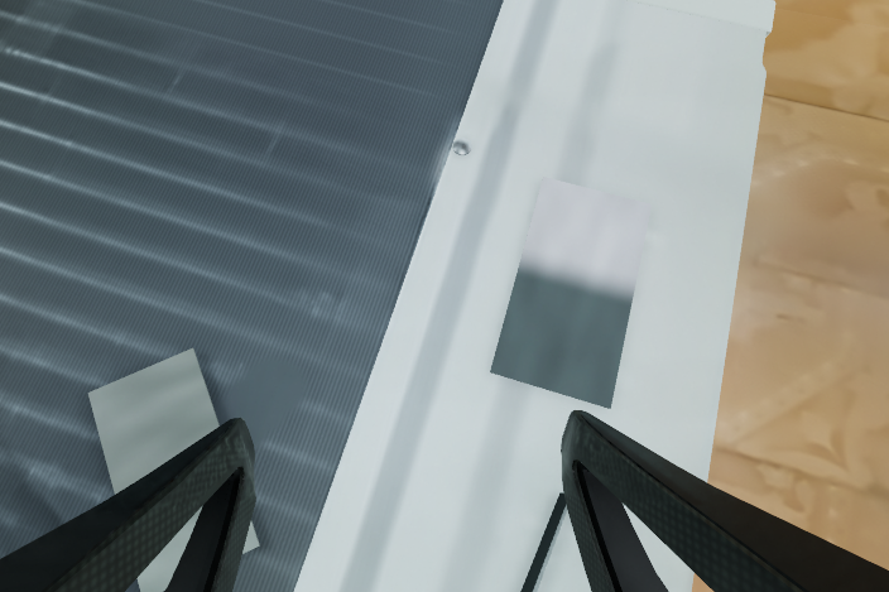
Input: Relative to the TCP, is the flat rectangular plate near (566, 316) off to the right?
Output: Yes
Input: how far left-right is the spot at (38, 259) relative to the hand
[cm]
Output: Left: 18.1 centimeters
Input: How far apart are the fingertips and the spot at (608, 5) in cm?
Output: Roughly 27.1 centimeters
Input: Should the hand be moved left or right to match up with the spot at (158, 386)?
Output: Left
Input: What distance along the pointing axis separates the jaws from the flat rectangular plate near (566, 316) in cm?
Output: Roughly 8.1 centimeters
